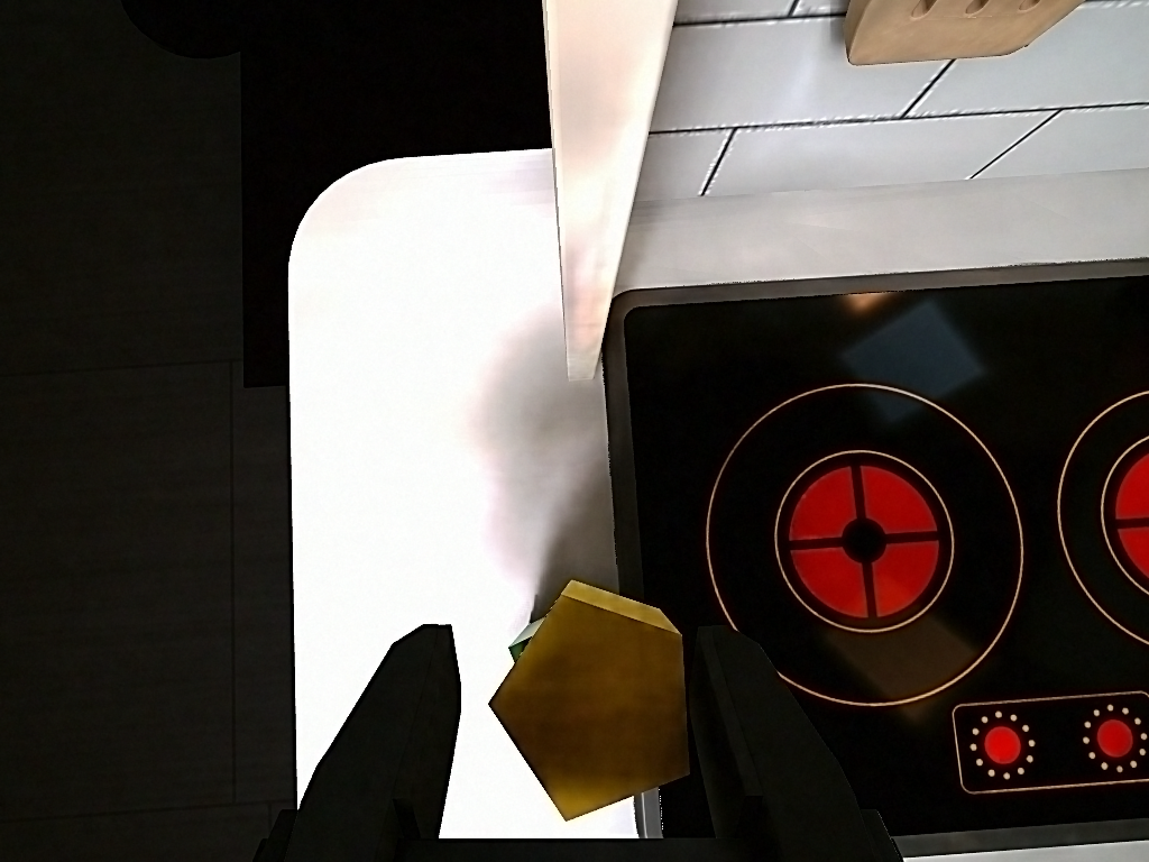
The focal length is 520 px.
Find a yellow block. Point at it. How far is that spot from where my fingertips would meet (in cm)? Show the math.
Where the fingertips would meet: pixel (575, 659), depth ≈ 11.6 cm
Yellow block: pixel (617, 696), depth ≈ 10.1 cm
Forward = object depth − fingertip depth = 10.1 − 11.6 = -1.5 cm
Right of the fingertips ≈ 0.8 cm
Down from the fingertips ≈ 0.1 cm
Distance = √(forward² + right² + down²) = √((-1.5)² + 0.8² + 0.1²) = 1.7 cm
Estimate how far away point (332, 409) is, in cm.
18.5
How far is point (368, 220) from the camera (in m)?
0.19
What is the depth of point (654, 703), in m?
0.10
